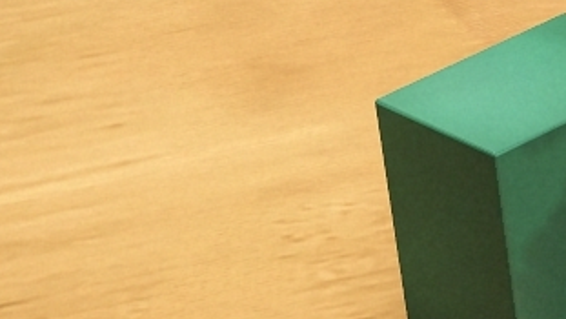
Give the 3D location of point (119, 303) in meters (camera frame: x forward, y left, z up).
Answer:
(0.515, 0.023, -0.020)

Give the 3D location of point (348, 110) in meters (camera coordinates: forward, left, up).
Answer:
(0.558, -0.010, 0.007)

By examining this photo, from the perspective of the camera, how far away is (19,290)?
0.522 metres

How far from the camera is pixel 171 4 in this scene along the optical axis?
602 millimetres

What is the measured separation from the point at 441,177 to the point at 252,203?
6.7cm

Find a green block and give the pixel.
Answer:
[534,159]

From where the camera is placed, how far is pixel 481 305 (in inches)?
18.78

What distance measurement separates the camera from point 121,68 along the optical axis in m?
0.583

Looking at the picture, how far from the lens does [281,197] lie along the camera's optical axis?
536 millimetres

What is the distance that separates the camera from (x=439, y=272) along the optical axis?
483 mm

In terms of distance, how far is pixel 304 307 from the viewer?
1.659 ft

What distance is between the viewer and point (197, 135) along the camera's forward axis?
0.558 meters

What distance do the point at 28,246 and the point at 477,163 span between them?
9.3 centimetres
